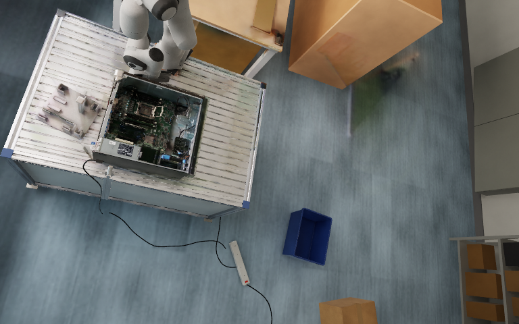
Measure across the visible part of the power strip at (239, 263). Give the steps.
Actual size ≈ 34.2 cm
Opposite edges: (232, 241), (246, 284)
Apparent size = √((246 − 232)² + (284 − 241)²) = 45 px
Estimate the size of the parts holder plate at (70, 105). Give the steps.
Actual size ≈ 20.7 cm
Opposite edges: (59, 130), (79, 93)
Apparent size = √((79 − 59)² + (130 − 93)²) = 42 px
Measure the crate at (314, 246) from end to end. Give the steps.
Actual size ≈ 41.1 cm
Opposite edges: (303, 261), (313, 211)
Apparent size = √((313 − 303)² + (261 − 211)²) = 51 px
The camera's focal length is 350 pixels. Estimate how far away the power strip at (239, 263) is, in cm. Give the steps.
Depth = focal length × actual size ÷ apparent size = 350 × 34.2 ÷ 45 = 266.0 cm
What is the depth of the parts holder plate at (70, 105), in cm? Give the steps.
Depth = focal length × actual size ÷ apparent size = 350 × 20.7 ÷ 42 = 172.5 cm
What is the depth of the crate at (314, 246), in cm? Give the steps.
Depth = focal length × actual size ÷ apparent size = 350 × 41.1 ÷ 51 = 282.1 cm
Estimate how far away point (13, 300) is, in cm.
207.6
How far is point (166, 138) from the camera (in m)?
1.838
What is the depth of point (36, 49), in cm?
244.3
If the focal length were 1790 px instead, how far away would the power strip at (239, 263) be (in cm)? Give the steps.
Depth = focal length × actual size ÷ apparent size = 1790 × 34.2 ÷ 45 = 1360.4 cm
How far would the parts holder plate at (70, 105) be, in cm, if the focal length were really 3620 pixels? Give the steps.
Depth = focal length × actual size ÷ apparent size = 3620 × 20.7 ÷ 42 = 1784.1 cm
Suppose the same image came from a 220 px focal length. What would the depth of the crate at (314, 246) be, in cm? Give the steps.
Depth = focal length × actual size ÷ apparent size = 220 × 41.1 ÷ 51 = 177.3 cm
